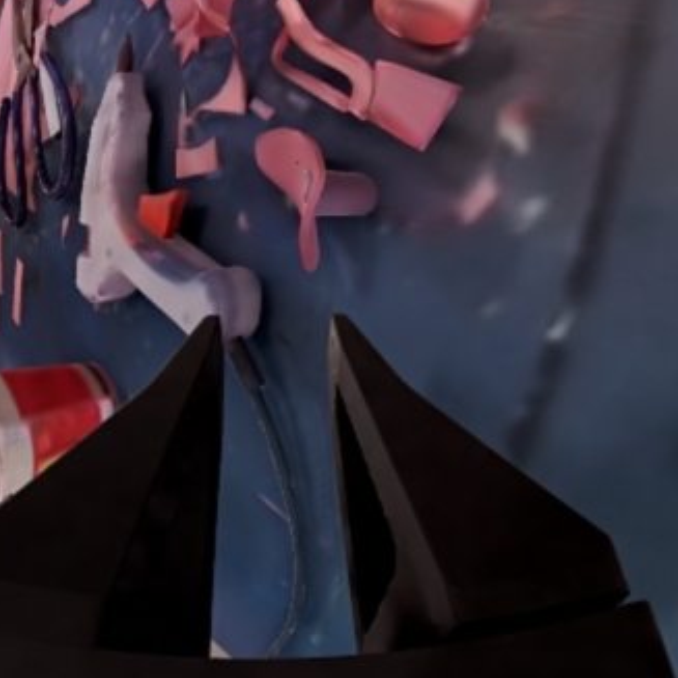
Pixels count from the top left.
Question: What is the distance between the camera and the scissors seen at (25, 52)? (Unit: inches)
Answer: It's about 11.2 in away.

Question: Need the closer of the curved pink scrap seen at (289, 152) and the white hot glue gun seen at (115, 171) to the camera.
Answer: Should be the curved pink scrap.

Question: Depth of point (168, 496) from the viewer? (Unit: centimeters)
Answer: Roughly 6.4 cm.

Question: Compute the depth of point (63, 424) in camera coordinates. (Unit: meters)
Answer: Roughly 0.260 m from the viewpoint.

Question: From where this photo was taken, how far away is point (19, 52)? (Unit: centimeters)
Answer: Roughly 29.1 cm from the viewpoint.

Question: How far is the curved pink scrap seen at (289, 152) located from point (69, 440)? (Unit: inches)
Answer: Around 7.9 in, point to point.

